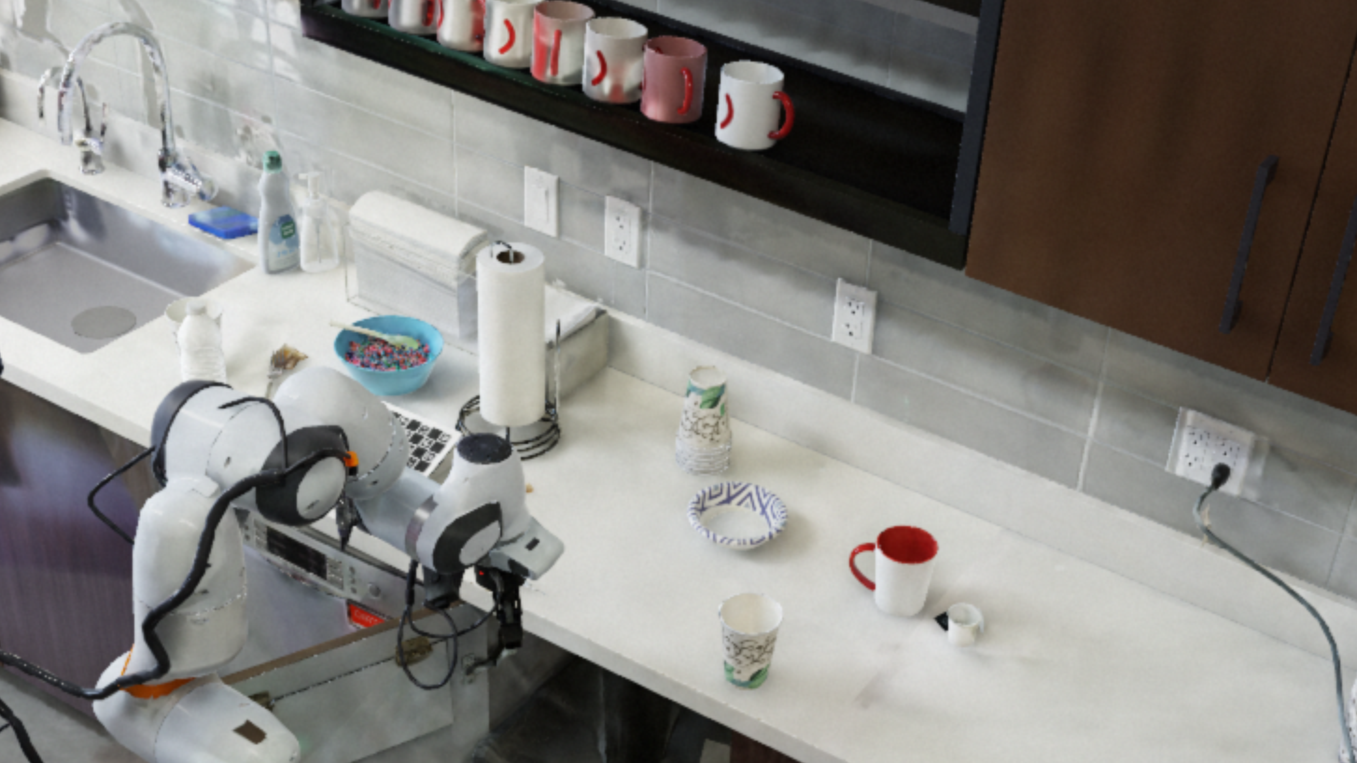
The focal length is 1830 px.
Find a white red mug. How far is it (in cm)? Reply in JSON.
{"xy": [902, 577], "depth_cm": 261.2}
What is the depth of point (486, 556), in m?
2.260
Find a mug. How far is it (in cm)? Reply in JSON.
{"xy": [624, 69], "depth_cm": 245.3}
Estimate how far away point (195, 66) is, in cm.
332.8
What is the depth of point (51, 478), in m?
3.078
